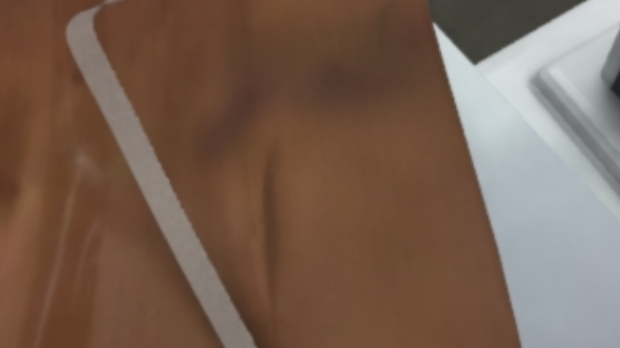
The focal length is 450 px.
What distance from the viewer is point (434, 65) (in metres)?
0.197

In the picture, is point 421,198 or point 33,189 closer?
point 421,198

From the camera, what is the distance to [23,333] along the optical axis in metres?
0.212

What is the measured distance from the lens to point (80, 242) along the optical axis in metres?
0.226

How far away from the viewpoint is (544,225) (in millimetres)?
299

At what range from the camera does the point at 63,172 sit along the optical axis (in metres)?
0.251

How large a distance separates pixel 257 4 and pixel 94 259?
0.152m

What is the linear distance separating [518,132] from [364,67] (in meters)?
0.178

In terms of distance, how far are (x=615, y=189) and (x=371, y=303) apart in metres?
0.701

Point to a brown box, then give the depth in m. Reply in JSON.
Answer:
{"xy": [92, 183], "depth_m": 0.240}

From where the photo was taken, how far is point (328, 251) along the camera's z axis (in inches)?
6.96

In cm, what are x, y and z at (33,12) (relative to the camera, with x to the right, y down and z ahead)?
(-18.1, -10.5, 30.8)

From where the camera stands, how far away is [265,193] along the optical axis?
19.8cm

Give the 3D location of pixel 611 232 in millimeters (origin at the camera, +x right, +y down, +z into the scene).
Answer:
(191, 37, 284)

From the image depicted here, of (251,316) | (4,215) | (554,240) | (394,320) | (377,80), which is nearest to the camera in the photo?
(394,320)

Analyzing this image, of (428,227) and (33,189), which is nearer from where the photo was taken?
(428,227)

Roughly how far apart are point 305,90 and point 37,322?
0.549ft

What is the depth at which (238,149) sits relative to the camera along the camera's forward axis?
214 millimetres
